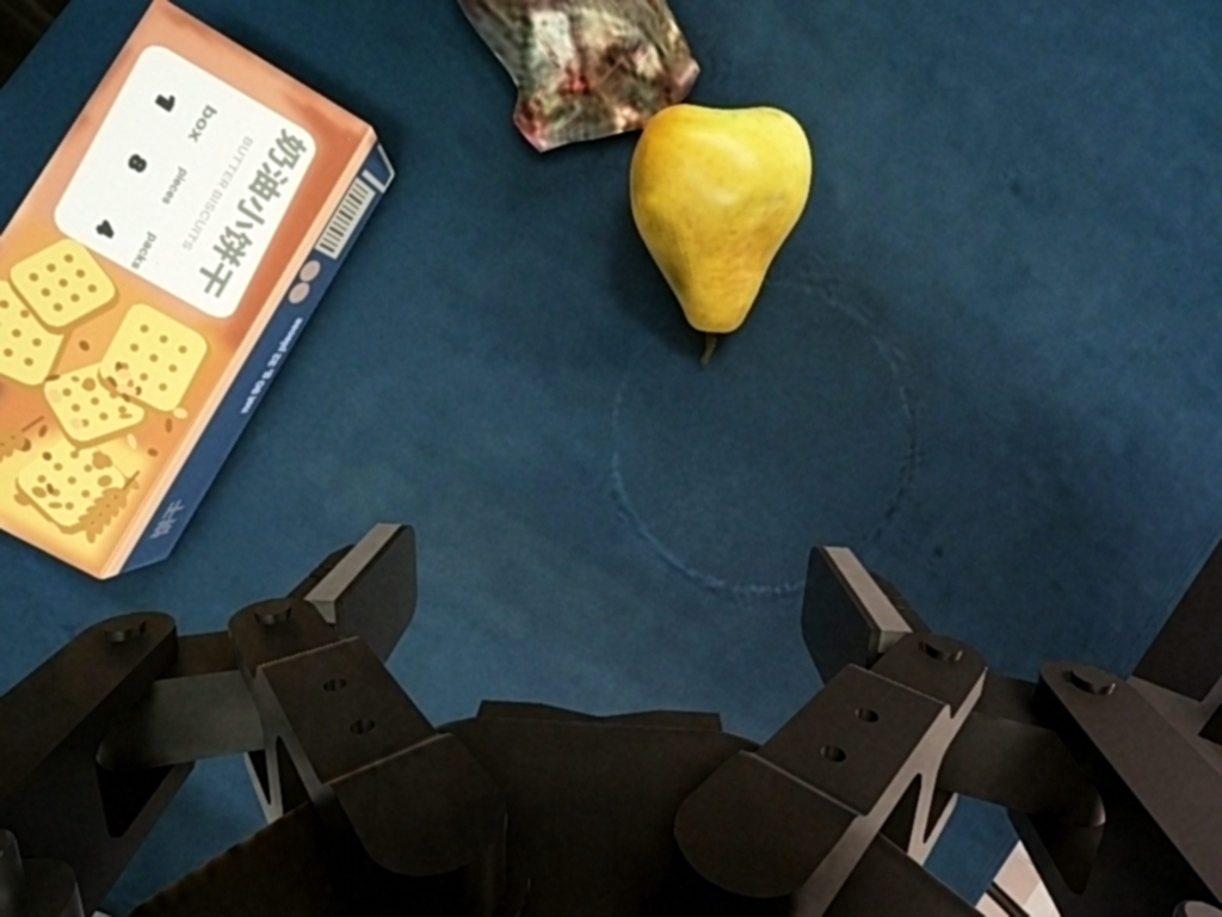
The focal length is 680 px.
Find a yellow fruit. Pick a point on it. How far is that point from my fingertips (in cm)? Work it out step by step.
Where the fingertips would meet: at (610, 564), depth ≈ 15.3 cm
Yellow fruit: at (723, 164), depth ≈ 25.3 cm
Forward = object depth − fingertip depth = 25.3 − 15.3 = 10.0 cm
Right of the fingertips ≈ 4.2 cm
Down from the fingertips ≈ -13.4 cm
Total distance = √(forward² + right² + down²) = √(10.0² + 4.2² + (-13.4)²) = 17.2 cm
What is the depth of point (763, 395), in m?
0.334
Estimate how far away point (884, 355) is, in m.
0.341
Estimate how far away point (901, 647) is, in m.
0.102
